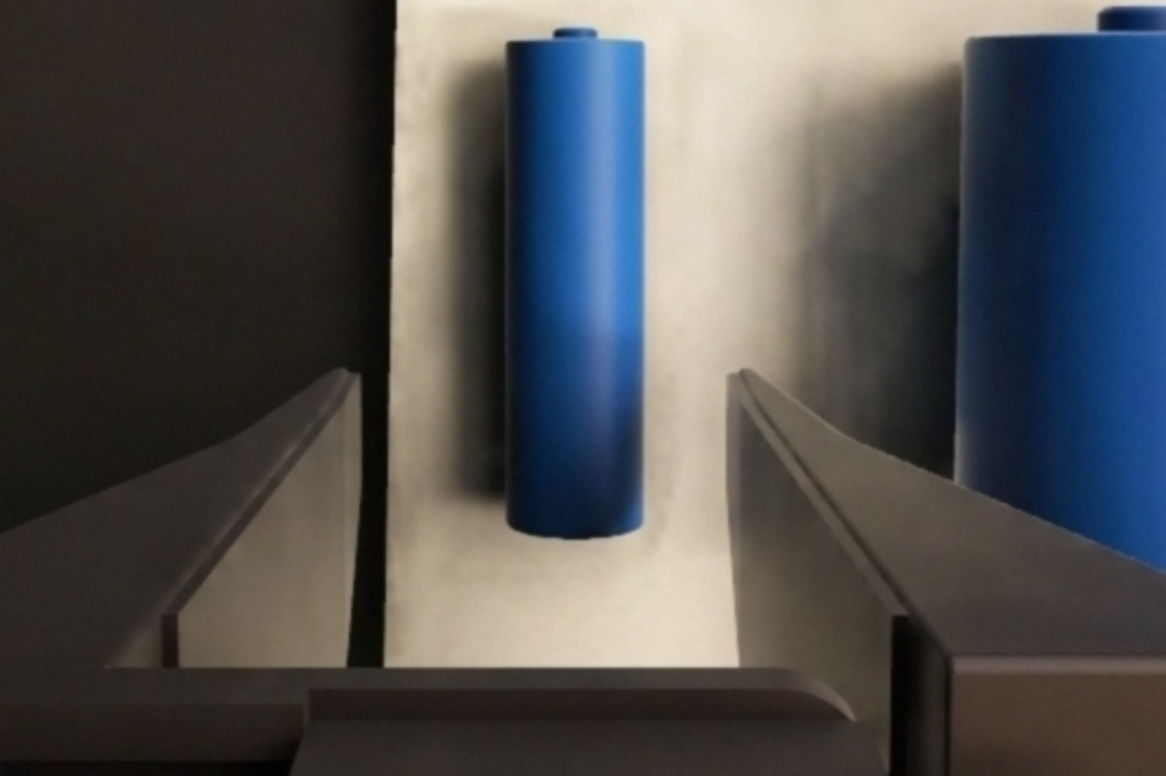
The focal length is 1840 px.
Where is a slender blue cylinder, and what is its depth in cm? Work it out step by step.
Pixel: (590, 194)
Opposite edges: (575, 28), (575, 539)
Span in pixels = 539 − 28 = 511 px
Physical span ≈ 5.0 cm
Depth = focal length × physical span ÷ span in pixels = 1840 × 5.0 ÷ 511 = 18.0 cm
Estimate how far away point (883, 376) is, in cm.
19.6
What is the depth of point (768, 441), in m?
0.150
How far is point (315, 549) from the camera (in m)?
0.151
